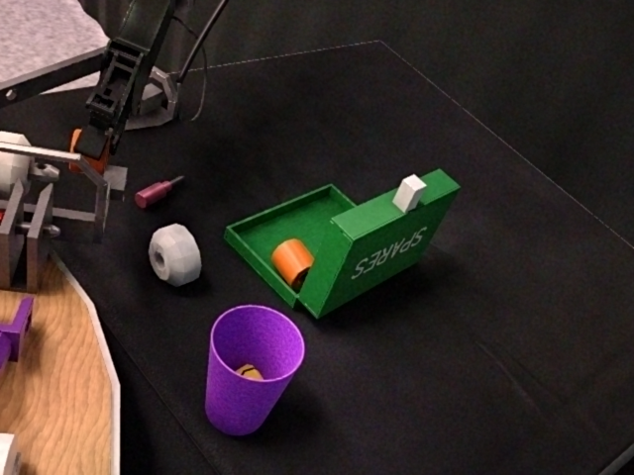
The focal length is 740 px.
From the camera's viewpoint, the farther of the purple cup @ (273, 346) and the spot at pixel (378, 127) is the spot at pixel (378, 127).
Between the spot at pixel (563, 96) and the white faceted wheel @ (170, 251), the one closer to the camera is the white faceted wheel @ (170, 251).
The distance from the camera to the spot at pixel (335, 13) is 57.4 in.
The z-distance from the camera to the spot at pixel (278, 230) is 27.2 in.
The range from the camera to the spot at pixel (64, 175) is 26.6 in.
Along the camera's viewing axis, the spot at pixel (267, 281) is 25.2 in out.
